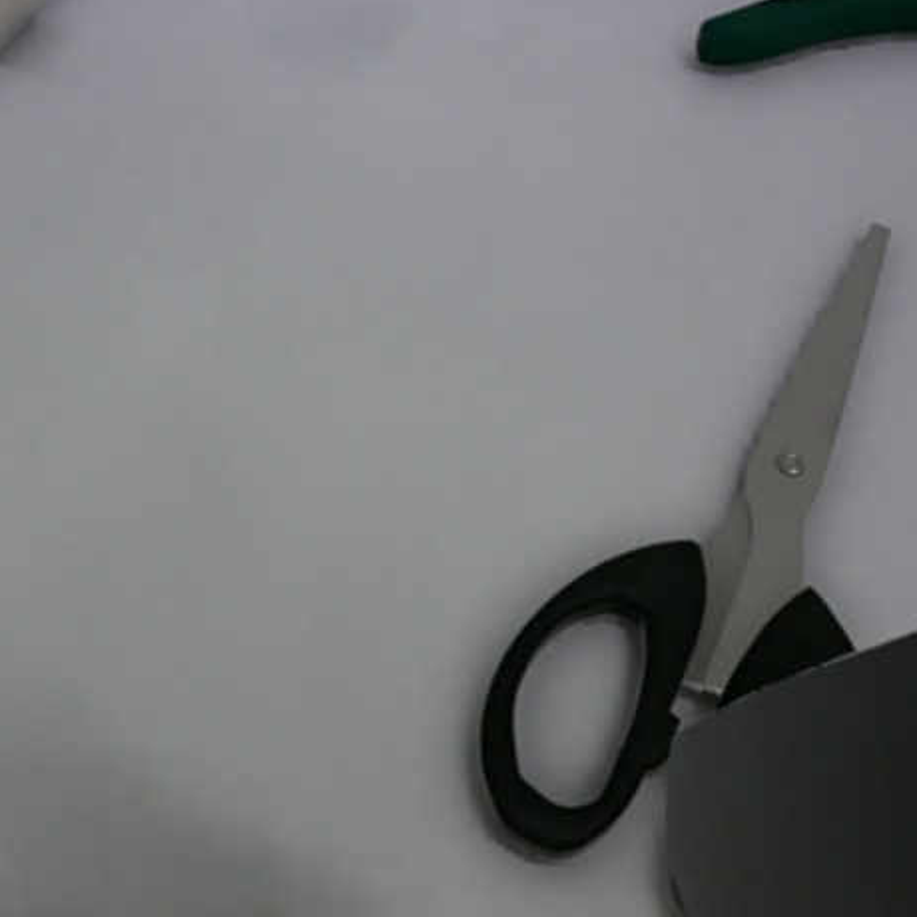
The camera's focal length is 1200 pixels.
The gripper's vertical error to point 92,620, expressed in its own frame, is 2 inches down.
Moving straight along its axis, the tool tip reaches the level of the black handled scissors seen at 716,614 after 4 inches.
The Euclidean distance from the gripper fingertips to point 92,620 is 5 inches.
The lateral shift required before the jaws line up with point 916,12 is 6 inches to the right.
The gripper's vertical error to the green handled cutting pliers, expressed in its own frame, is 2 inches up.
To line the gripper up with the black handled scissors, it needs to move 3 inches to the right.
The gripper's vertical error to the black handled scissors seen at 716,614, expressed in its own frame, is 2 inches down.
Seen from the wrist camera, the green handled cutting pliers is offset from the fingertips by 5 inches to the right.
